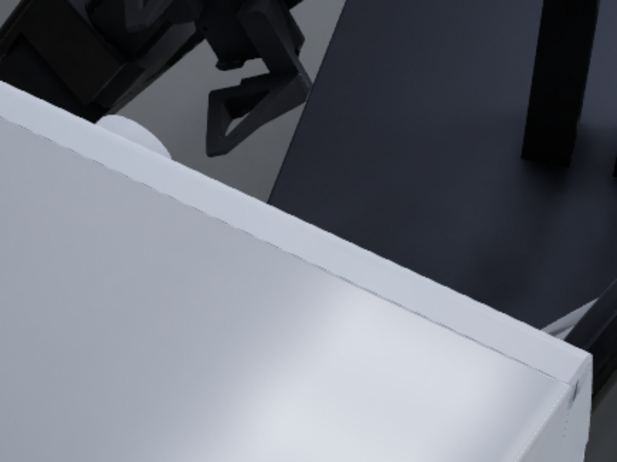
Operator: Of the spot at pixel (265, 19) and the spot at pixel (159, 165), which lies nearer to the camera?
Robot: The spot at pixel (159, 165).
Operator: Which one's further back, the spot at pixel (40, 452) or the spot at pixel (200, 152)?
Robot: The spot at pixel (200, 152).
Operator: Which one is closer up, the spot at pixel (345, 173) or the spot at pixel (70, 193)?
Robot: The spot at pixel (70, 193).
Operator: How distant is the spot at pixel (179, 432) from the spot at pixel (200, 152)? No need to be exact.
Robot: 142 cm.
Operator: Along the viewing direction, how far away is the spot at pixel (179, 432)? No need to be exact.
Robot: 85 cm.
